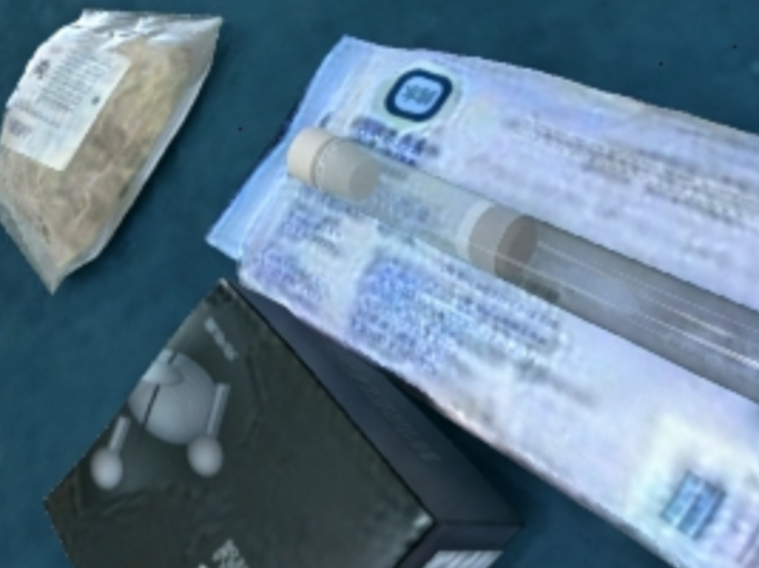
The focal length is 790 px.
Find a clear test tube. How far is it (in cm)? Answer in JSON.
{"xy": [544, 265], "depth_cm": 20.8}
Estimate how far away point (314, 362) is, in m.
0.242
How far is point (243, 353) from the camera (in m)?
0.244
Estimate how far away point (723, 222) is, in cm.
21.0
